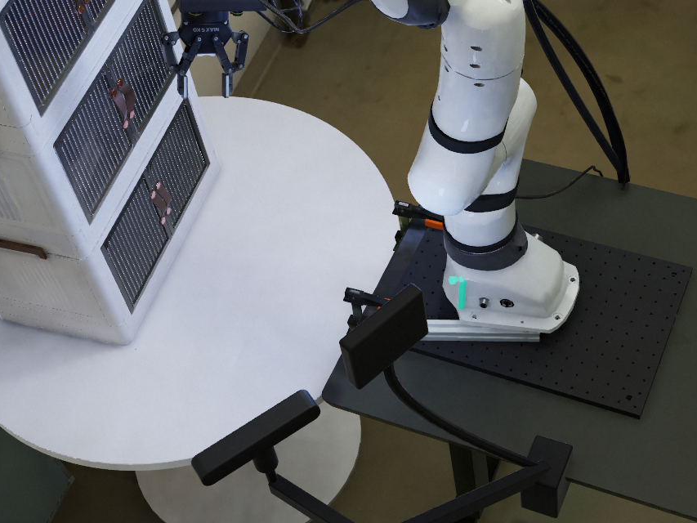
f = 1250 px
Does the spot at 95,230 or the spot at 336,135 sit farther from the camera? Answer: the spot at 336,135
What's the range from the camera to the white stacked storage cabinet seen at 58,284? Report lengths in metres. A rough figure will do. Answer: 2.3 meters
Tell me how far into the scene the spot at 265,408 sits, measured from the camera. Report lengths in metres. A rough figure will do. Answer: 2.3 meters
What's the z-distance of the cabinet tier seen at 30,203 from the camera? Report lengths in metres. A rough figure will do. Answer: 2.1 meters
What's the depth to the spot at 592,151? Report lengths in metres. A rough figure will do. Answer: 3.5 meters
